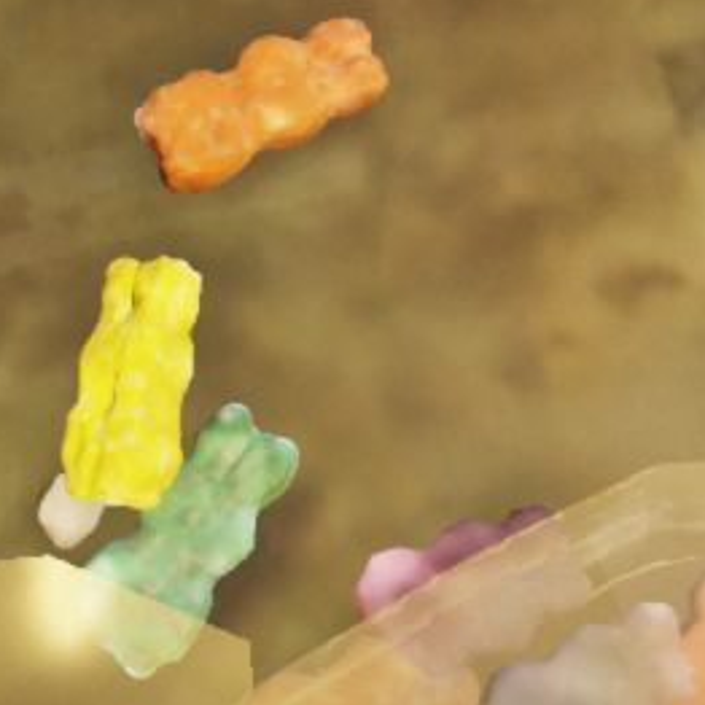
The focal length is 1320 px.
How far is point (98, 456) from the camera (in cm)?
13.9
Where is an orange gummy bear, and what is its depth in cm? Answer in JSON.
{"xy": [302, 82], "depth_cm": 15.2}
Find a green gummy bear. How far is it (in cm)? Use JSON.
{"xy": [224, 461], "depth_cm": 14.2}
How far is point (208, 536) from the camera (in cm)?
13.9
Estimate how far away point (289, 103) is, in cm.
15.1
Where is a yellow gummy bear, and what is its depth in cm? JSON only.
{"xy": [149, 361], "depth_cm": 13.9}
